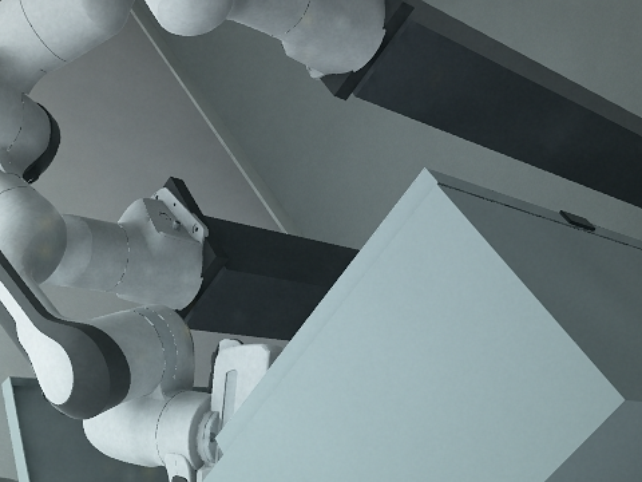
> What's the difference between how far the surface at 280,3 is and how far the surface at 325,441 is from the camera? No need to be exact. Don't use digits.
Forty-seven centimetres.
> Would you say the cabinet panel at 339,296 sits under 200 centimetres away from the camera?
Yep.
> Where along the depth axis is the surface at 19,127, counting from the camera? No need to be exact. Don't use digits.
One hundred twenty-four centimetres.
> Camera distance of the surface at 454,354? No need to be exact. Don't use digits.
Seventy-four centimetres.
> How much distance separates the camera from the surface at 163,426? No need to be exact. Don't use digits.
One hundred four centimetres.
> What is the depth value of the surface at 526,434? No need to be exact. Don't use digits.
Sixty-nine centimetres.
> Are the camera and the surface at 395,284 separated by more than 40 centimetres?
Yep.
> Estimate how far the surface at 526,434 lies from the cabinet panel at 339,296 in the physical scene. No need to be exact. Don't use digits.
Twenty-one centimetres.
